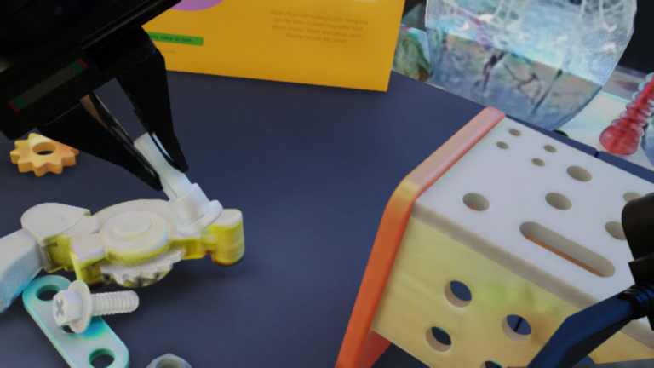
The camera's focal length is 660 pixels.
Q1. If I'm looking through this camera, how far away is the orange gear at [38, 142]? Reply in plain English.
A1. It's 0.581 m away.

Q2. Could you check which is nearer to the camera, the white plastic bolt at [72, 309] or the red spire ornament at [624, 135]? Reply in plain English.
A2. The white plastic bolt, it seems.

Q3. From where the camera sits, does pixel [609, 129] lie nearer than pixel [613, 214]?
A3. No

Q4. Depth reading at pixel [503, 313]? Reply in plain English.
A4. Somewhere near 0.346 m.

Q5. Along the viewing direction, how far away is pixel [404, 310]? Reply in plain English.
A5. Roughly 0.383 m.

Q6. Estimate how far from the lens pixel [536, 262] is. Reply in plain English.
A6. 0.328 m from the camera.

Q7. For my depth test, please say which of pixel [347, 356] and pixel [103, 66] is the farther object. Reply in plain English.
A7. I think pixel [347, 356].

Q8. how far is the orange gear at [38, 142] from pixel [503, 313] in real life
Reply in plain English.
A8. It comes to 0.432 m.

